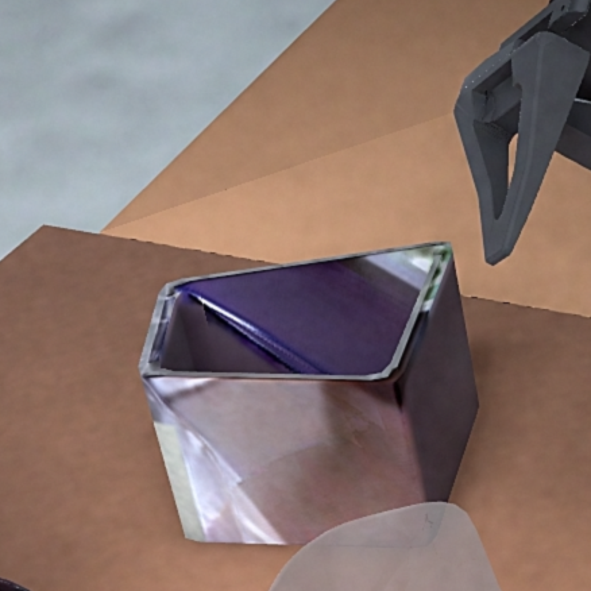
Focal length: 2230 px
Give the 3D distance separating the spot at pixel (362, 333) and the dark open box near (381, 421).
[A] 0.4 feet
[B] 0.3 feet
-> A
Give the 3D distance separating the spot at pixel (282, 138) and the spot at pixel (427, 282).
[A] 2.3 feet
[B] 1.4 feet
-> B
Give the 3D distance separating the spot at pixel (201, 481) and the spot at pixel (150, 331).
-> 0.3 feet.
